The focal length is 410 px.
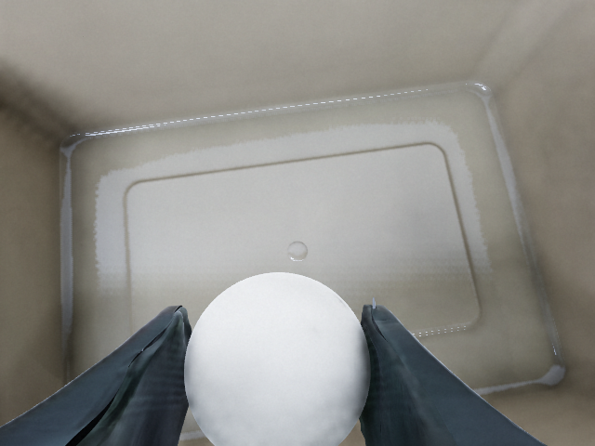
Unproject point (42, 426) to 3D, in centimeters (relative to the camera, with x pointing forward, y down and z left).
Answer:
(5.4, 2.6, 3.3)

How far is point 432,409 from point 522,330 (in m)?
0.176

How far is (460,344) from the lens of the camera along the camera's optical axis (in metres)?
0.203

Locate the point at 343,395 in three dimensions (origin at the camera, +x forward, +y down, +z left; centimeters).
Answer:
(7.5, 3.2, -0.8)

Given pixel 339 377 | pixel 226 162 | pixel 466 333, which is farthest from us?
pixel 226 162

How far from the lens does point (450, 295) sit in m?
0.207

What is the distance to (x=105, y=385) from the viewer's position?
0.204 ft

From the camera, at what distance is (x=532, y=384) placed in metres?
0.198

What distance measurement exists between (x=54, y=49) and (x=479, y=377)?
245 millimetres

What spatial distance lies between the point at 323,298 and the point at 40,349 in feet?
0.549

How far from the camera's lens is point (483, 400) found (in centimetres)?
6.0

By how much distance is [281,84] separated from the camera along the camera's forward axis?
0.706 feet

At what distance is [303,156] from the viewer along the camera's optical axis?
0.225m

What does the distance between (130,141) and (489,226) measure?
0.650 ft

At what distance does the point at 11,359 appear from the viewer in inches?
6.85

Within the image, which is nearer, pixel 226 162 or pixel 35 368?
pixel 35 368

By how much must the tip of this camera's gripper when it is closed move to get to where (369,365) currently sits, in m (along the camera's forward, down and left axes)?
(-0.014, 0.003, -0.019)

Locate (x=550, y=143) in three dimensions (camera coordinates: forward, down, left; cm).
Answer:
(19.6, -3.8, -12.0)

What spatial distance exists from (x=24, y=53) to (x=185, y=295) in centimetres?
12.9

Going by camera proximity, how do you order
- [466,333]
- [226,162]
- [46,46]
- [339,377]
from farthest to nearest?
[226,162]
[466,333]
[46,46]
[339,377]

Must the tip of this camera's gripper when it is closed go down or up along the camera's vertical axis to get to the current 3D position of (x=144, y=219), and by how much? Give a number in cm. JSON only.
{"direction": "up", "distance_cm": 2.9}

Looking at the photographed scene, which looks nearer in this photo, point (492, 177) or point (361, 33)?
point (361, 33)

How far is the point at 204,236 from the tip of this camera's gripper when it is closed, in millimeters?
124

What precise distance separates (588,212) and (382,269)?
3.68 inches

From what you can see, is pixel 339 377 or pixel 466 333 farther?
pixel 466 333

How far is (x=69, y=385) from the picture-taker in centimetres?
6.4

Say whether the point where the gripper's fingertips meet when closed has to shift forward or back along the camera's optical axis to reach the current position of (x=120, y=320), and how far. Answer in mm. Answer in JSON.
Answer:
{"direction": "forward", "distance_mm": 106}
